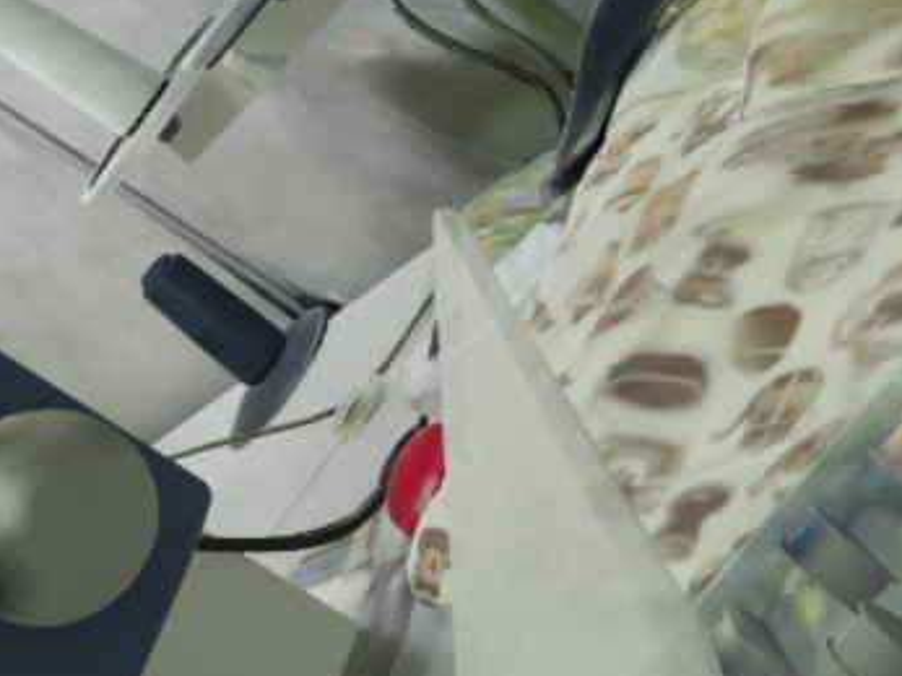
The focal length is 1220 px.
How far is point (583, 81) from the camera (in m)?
0.425
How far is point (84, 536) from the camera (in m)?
0.381
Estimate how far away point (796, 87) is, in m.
0.306
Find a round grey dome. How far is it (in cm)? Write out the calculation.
Position in the image: (63, 529)
Opposite edges: (45, 408), (45, 625)
Span in the image = 625 − 408 = 217 px
Physical span ≈ 6.7 cm
Distance from the camera = focal length × physical span ÷ span in the image = 1220 × 6.7 ÷ 217 = 37.7 cm
